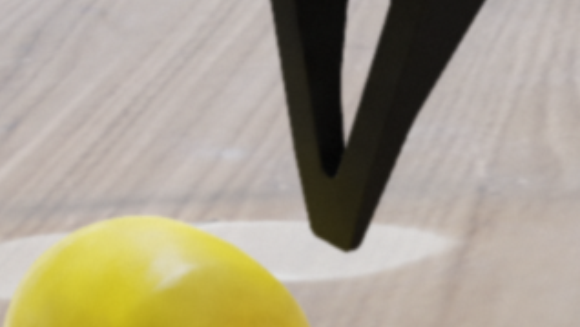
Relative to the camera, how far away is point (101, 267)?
1.571 ft

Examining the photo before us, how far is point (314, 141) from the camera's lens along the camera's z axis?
505 mm

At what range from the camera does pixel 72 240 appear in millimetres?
494

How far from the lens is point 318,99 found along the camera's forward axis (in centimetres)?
50.5

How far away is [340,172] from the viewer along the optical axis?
498 millimetres

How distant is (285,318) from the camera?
0.48 metres

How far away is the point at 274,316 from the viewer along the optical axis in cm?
47.4
